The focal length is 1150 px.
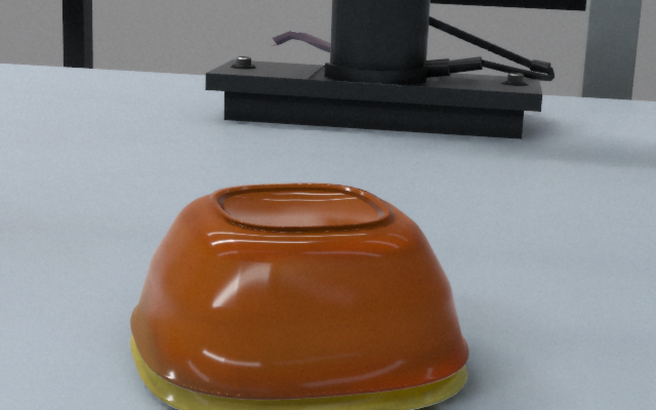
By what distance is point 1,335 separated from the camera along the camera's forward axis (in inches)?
13.94

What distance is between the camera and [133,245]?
1.486 feet

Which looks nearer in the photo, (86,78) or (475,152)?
(475,152)

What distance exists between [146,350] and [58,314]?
0.065 metres

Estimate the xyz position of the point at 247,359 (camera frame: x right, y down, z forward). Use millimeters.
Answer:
(-21, 40, 297)

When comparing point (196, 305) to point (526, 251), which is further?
point (526, 251)

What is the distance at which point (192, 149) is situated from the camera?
637 mm

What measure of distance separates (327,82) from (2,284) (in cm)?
34.2

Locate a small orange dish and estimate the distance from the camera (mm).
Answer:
(212, 323), 299 mm

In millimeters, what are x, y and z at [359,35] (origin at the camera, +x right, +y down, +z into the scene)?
(19, -104, 704)

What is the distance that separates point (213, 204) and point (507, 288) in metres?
0.135

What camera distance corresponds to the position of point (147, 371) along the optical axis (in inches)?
12.65

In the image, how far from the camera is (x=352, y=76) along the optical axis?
708 millimetres

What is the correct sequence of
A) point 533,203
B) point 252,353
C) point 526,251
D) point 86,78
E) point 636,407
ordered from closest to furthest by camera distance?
point 252,353, point 636,407, point 526,251, point 533,203, point 86,78

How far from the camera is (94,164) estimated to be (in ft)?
1.938

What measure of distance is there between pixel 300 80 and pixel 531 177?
17.7 centimetres

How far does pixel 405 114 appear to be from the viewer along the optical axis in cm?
71.1

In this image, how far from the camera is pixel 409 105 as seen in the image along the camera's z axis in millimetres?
709
